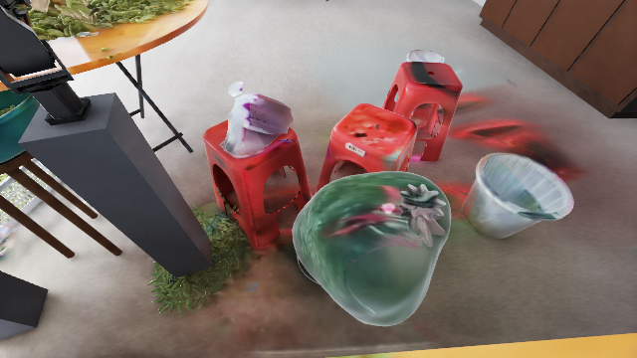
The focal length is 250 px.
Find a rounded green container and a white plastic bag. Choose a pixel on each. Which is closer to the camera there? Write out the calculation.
Rounded green container: at (382, 239), depth ≈ 55.1 cm
White plastic bag: at (252, 113), depth ≈ 83.3 cm
Compare the depths: 55.1 < 83.3
Closer: rounded green container
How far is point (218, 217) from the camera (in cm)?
120.6
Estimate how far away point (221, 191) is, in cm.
126.8
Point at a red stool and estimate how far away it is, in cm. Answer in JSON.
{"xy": [230, 168], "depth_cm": 86.0}
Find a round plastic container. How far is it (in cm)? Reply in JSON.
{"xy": [508, 211], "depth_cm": 102.0}
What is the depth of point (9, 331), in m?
0.86
